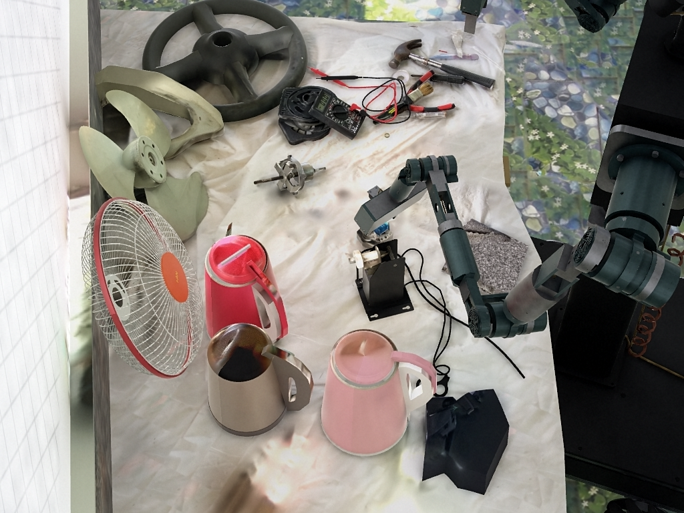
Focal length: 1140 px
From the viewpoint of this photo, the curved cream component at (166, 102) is 2.68 m away.
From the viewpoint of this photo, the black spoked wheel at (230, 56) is 2.74 m away.
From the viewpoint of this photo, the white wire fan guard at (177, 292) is 2.20 m away.
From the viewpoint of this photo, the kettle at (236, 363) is 2.09 m away.
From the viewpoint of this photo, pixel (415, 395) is 2.15 m away.
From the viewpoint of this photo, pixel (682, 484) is 2.50 m away.
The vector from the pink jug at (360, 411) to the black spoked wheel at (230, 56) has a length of 1.05 m.
